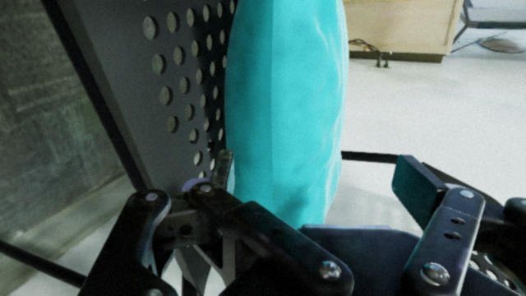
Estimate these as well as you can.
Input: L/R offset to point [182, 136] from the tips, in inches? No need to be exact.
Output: Roughly 4 in left.
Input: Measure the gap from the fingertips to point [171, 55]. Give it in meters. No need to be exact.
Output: About 0.12 m.
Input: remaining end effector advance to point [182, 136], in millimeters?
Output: Point [182, 136] is 58 mm ahead.
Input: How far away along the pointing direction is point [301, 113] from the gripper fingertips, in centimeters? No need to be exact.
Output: Estimated 4 cm.
